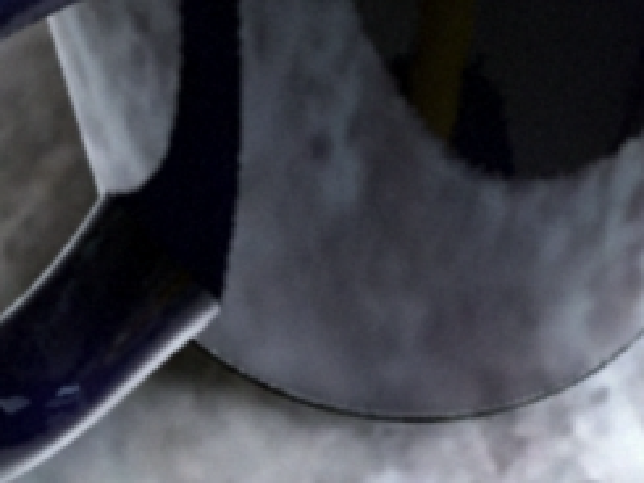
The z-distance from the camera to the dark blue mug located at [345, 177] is 10.2 cm.
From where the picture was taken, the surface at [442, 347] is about 13.1 cm away.
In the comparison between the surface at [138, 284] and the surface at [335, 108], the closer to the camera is the surface at [335, 108].
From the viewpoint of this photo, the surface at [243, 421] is 15.3 cm away.
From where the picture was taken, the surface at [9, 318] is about 13.9 cm away.
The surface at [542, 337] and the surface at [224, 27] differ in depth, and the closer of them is the surface at [224, 27].
